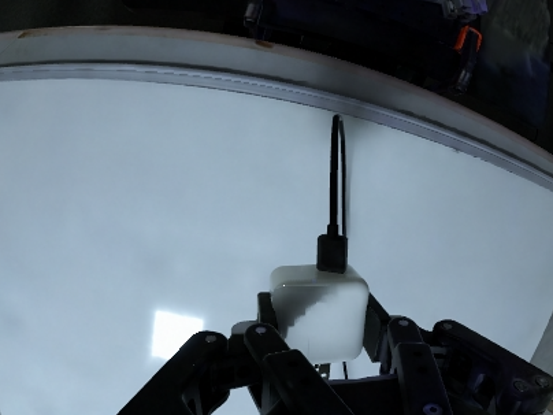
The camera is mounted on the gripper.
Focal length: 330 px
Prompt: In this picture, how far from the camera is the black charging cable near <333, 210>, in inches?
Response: About 5.8in

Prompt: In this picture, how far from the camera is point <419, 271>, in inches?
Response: About 14.0in

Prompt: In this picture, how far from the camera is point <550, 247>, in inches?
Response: About 14.4in

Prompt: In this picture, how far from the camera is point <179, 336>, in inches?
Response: About 13.8in

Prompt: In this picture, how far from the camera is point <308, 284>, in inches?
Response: About 5.5in

